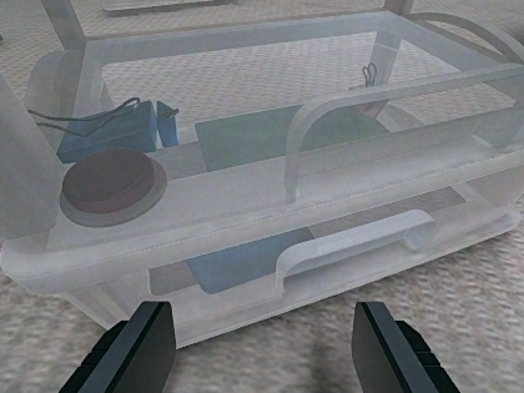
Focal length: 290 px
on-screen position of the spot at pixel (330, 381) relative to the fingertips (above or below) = below
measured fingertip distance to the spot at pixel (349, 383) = 5 cm
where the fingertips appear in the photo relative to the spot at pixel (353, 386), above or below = above
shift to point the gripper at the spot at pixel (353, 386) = 3 cm to the right / 4 cm down
